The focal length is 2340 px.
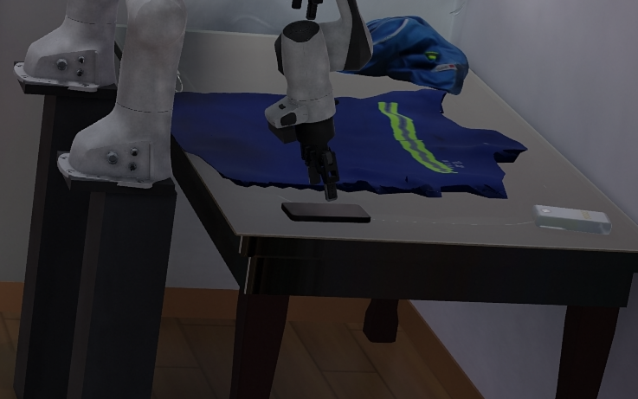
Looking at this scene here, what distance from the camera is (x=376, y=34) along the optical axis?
5.533 metres

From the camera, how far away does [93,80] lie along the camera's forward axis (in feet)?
16.550

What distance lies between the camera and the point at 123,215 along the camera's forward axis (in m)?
4.510

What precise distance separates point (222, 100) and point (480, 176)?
0.658 metres

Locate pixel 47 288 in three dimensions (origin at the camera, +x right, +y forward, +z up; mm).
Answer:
(-603, 5184, -198)

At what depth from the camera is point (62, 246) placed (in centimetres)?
515.9

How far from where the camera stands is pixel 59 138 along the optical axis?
16.636ft

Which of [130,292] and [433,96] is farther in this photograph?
[433,96]

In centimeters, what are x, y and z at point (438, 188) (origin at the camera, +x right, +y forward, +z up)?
(24.1, 471.8, 2.3)

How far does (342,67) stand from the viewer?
4452 mm

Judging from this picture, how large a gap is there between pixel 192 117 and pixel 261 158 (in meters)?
0.276

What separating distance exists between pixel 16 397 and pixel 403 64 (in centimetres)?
119.1

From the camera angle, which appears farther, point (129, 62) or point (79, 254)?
point (79, 254)

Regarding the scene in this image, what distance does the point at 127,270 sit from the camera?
455.2 centimetres

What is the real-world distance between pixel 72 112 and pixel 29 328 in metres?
0.520

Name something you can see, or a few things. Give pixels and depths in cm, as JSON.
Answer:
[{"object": "white charger block", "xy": [570, 215], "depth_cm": 464.7}, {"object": "black rectangular slab", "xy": [355, 216], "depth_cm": 449.5}, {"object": "dark blue work jacket", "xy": [412, 136], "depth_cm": 505.4}]

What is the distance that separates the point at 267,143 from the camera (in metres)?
4.871
